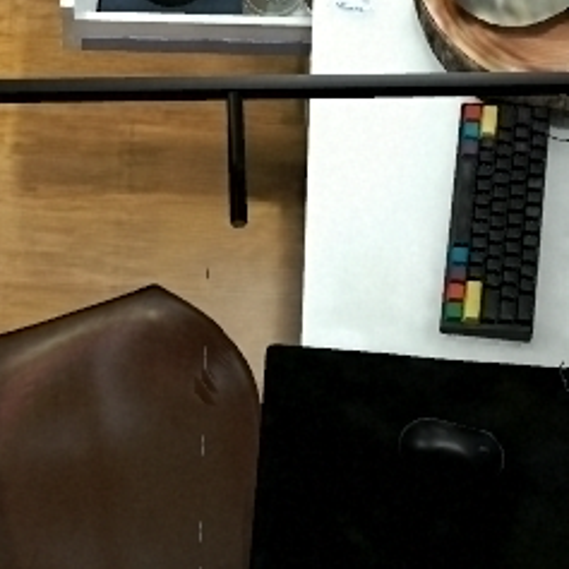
Question: Tell me the distance from the camera to the keyboard.
[A] 2.54m [B] 3.93m
Answer: B

Question: What's the actual width across the keyboard?
[A] 0.31m [B] 0.18m [C] 0.06m [D] 0.10m
Answer: D

Question: Let's figure out how wide the black computer mouse at pixel (433, 435) is.
[A] 0.06m [B] 0.03m
Answer: A

Question: how far is the black computer mouse at pixel (433, 435) from the keyboard at pixel (478, 248) in real life
[A] 0.25m [B] 0.48m
Answer: A

Question: Determine the length of the black computer mouse at pixel (433, 435).
[A] 0.12m [B] 0.06m
Answer: A

